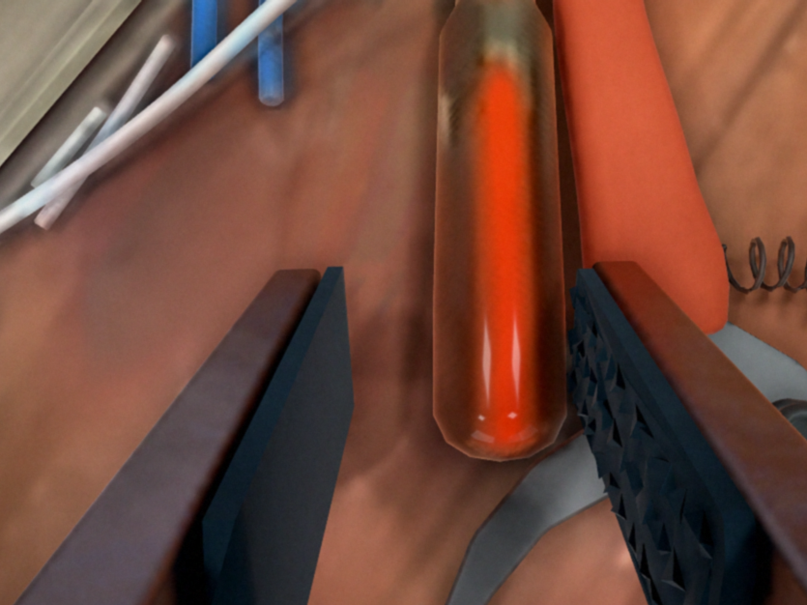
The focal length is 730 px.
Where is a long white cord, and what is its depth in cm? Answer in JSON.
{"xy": [237, 44], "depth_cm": 10.4}
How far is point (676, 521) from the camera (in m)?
0.053
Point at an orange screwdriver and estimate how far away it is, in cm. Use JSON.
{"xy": [481, 198], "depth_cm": 9.6}
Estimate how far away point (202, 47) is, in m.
0.115
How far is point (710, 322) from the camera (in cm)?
9.9
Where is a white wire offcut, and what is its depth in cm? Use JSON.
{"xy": [97, 118], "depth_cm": 11.4}
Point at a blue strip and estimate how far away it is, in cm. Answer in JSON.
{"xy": [273, 97], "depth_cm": 11.4}
